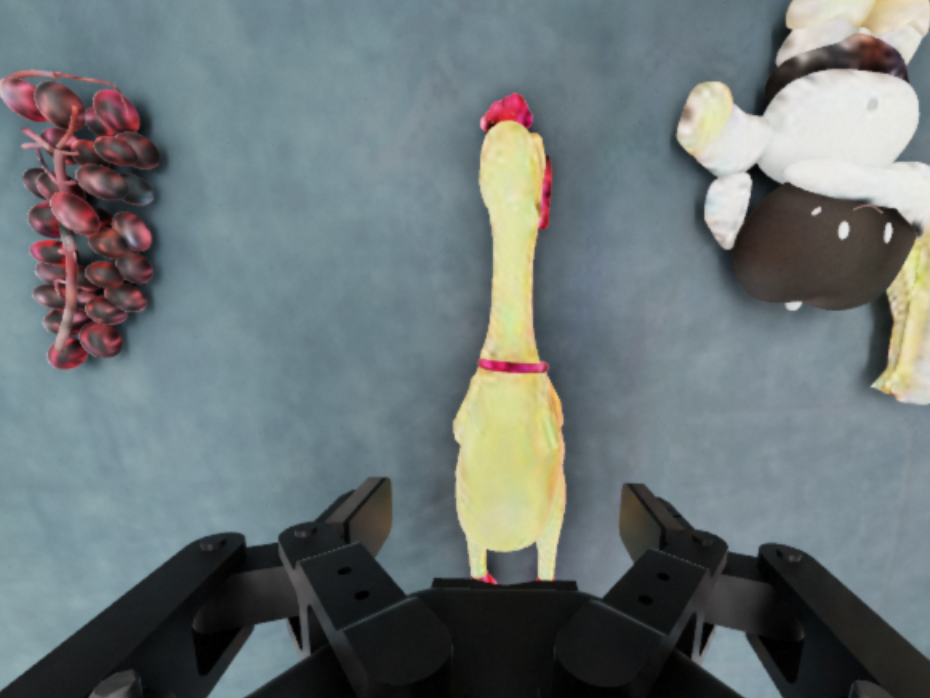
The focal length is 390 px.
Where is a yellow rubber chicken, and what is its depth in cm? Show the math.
Position in the image: (506, 490)
Edges: (494, 102), (513, 550)
Apparent size = sqrt((513 - 494)**2 + (550 - 102)**2) = 448 px
True size ~ 25.1 cm
Depth = focal length * true size / apparent size = 390 * 25.1 / 448 = 21.9 cm
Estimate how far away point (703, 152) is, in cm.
22.3
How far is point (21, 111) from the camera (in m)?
0.206
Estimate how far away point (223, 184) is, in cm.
24.0
